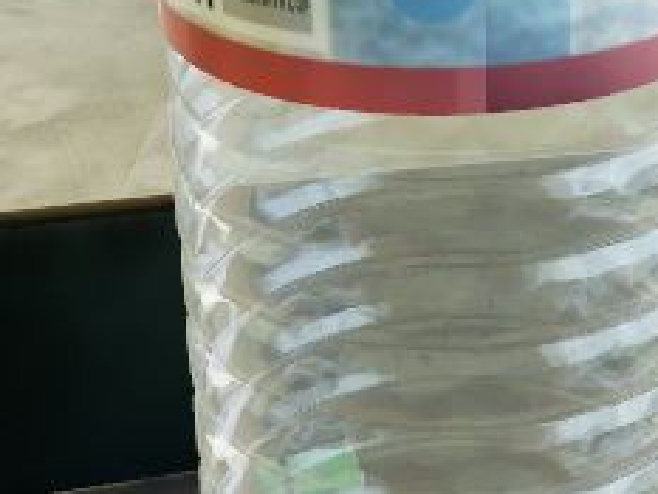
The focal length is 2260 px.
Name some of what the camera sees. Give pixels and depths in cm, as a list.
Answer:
- clear water bottle (430, 170): 22.2 cm

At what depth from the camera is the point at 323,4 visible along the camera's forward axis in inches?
8.49

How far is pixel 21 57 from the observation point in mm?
508

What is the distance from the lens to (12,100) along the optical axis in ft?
1.60

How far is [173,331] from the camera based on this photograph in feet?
1.05

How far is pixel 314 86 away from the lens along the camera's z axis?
22.0 centimetres

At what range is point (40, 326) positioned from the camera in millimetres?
317

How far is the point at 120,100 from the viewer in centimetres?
48.4
